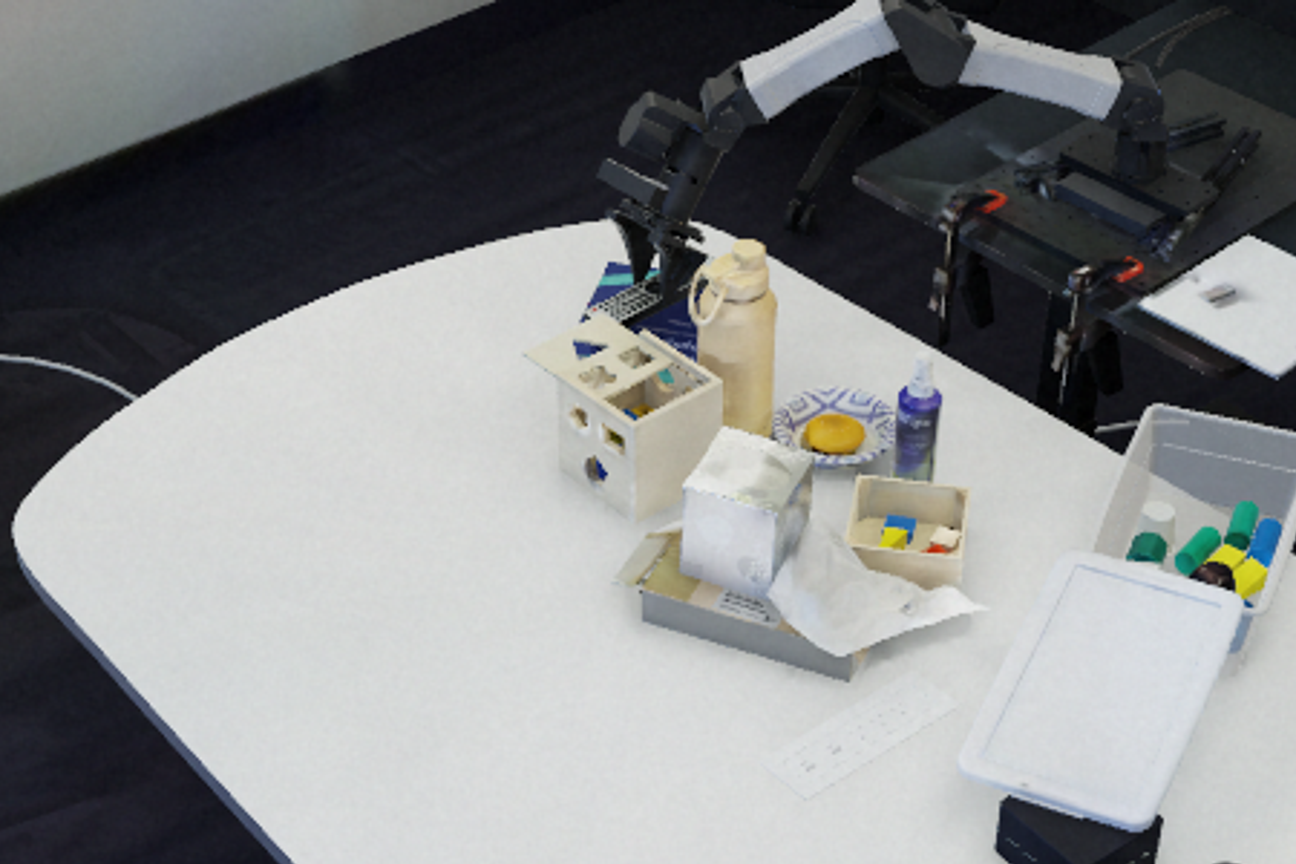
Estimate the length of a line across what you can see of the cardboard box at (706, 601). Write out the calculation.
Real span ≈ 26.7 cm
Edge pixels: (630, 554), (824, 676)
Apparent span = √((824 - 630)² + (676 - 554)²) = 229 px
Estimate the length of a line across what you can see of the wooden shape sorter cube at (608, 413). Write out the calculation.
Real span ≈ 19.5 cm
Edge pixels: (567, 476), (659, 338)
Apparent span = √((659 - 567)² + (476 - 338)²) = 166 px
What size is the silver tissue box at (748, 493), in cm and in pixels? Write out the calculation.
Real span ≈ 17.1 cm
Edge pixels: (720, 587), (766, 438)
Apparent span = √((766 - 720)² + (587 - 438)²) = 156 px
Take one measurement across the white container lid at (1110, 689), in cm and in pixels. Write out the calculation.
Real span ≈ 20.8 cm
Edge pixels: (1011, 647), (1197, 727)
Apparent span = √((1197 - 1011)² + (727 - 647)²) = 202 px
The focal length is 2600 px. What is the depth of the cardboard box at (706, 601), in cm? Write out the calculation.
Depth = focal length × real span / apparent span = 2600 × 26.7 / 229 = 303.1 cm
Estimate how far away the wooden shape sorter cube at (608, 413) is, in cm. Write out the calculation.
Depth = focal length × real span / apparent span = 2600 × 19.5 / 166 = 305.4 cm
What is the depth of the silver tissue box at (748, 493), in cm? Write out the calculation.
Depth = focal length × real span / apparent span = 2600 × 17.1 / 156 = 285.0 cm
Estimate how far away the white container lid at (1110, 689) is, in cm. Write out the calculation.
Depth = focal length × real span / apparent span = 2600 × 20.8 / 202 = 267.7 cm
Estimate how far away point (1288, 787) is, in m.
2.679
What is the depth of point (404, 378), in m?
3.260
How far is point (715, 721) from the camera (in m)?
2.774
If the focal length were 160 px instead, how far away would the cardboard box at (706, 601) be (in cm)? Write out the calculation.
Depth = focal length × real span / apparent span = 160 × 26.7 / 229 = 18.7 cm
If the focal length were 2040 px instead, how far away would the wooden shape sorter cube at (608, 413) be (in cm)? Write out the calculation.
Depth = focal length × real span / apparent span = 2040 × 19.5 / 166 = 239.6 cm
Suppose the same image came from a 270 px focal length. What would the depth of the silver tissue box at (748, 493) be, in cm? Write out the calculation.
Depth = focal length × real span / apparent span = 270 × 17.1 / 156 = 29.6 cm
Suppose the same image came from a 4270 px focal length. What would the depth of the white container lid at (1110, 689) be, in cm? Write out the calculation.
Depth = focal length × real span / apparent span = 4270 × 20.8 / 202 = 439.7 cm
